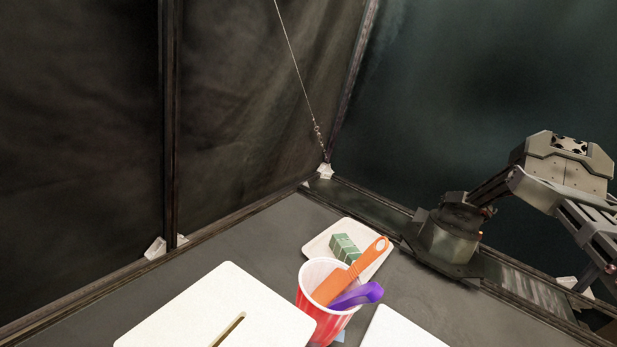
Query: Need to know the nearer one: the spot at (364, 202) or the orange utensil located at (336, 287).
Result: The orange utensil located at (336, 287) is in front.
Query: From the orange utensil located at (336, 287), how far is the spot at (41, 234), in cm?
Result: Best guess: 39.0cm.
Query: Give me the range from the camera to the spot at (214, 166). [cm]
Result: Maybe 52.3cm.
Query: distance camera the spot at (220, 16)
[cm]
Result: 40.3cm, roughly.
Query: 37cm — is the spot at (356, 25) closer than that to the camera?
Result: No.
